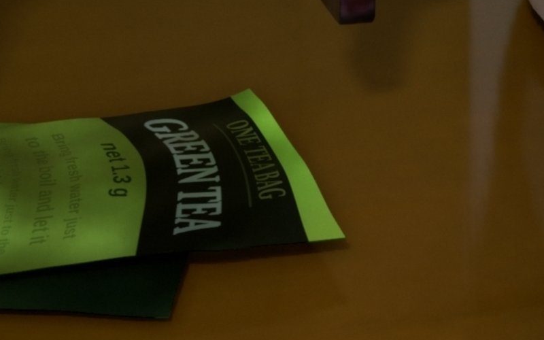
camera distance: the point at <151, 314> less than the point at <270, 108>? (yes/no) Yes.
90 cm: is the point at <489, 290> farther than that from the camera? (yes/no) No.
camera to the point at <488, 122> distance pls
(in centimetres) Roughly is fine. 59 cm.
